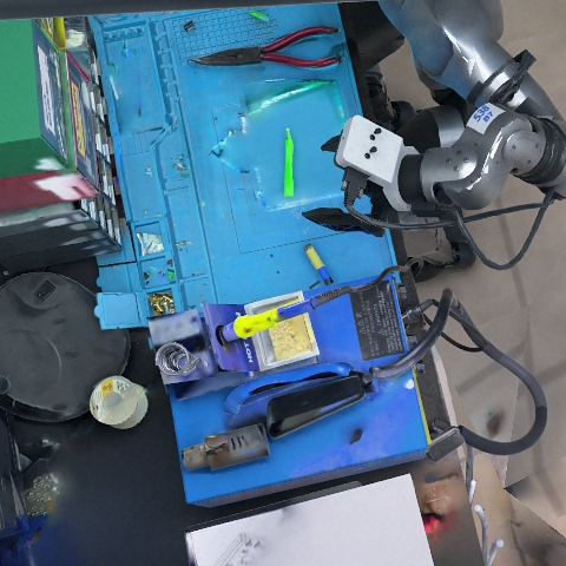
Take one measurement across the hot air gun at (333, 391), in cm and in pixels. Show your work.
Physical size ≈ 11.5 cm
Edge pixels: (266, 422), (371, 374)
Size in pixels = √((371 − 266)² + (422 − 374)²) = 115 px
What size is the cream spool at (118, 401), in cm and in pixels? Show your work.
Physical size ≈ 5.4 cm
Edge pixels: (107, 424), (129, 379)
Size in pixels = √((129 − 107)² + (424 − 379)²) = 50 px
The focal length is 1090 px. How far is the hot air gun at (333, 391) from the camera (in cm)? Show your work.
Distance = focal length × physical size ÷ size in pixels = 1090 × 11.5 ÷ 115 = 109.0 cm
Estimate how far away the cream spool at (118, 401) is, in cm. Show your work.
Distance = focal length × physical size ÷ size in pixels = 1090 × 5.4 ÷ 50 = 117.7 cm
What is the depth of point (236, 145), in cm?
133.5
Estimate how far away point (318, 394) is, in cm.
110.5
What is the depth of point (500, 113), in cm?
102.3
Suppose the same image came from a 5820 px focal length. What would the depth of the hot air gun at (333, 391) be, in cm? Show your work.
Distance = focal length × physical size ÷ size in pixels = 5820 × 11.5 ÷ 115 = 582.0 cm
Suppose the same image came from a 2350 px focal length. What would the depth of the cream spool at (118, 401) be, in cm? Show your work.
Distance = focal length × physical size ÷ size in pixels = 2350 × 5.4 ÷ 50 = 253.8 cm
